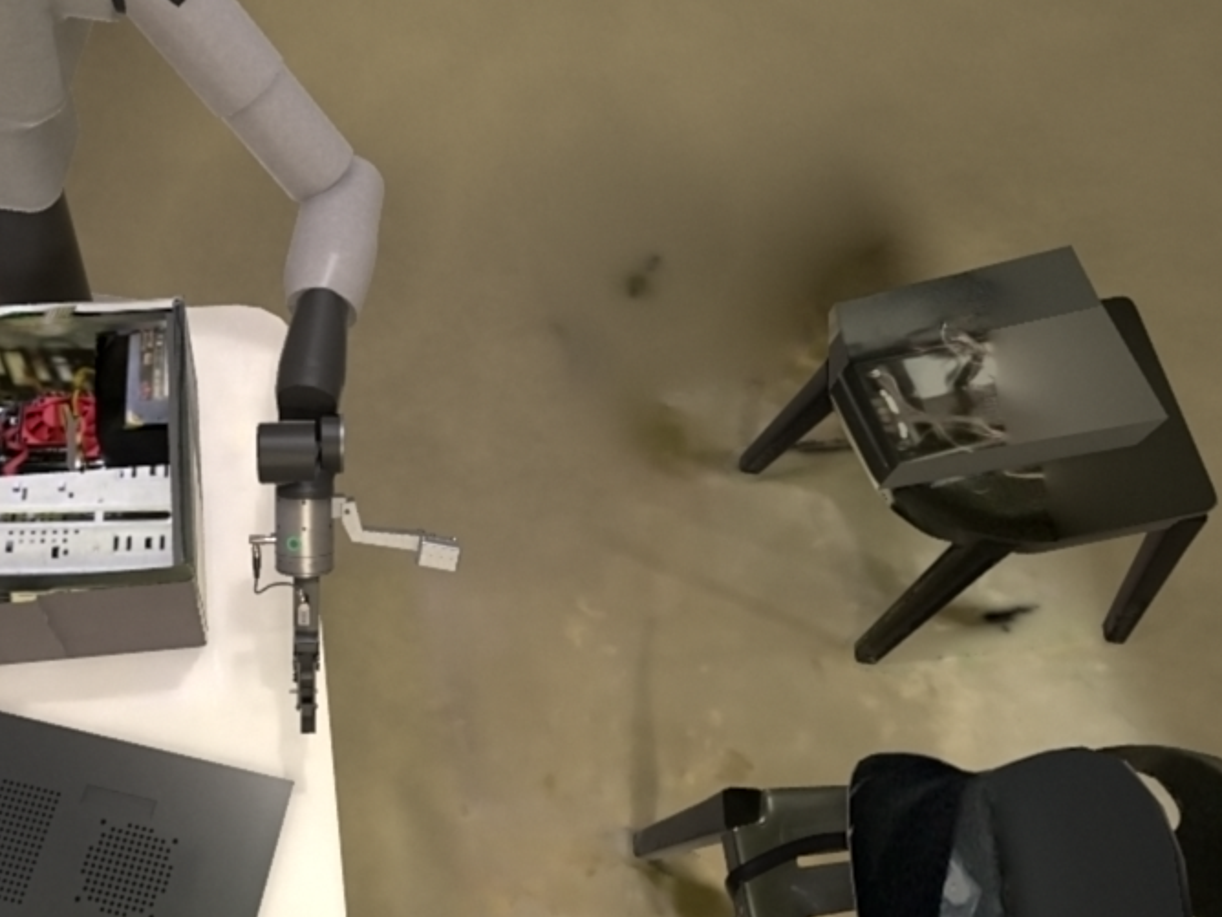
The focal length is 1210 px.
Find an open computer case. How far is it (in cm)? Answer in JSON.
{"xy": [932, 405], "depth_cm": 186.5}
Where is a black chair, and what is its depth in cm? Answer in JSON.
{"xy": [1074, 496], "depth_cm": 191.0}
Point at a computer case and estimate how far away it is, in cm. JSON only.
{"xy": [85, 467], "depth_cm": 137.3}
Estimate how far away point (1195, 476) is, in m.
1.95
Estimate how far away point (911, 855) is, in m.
1.49
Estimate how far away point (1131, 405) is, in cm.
190.1
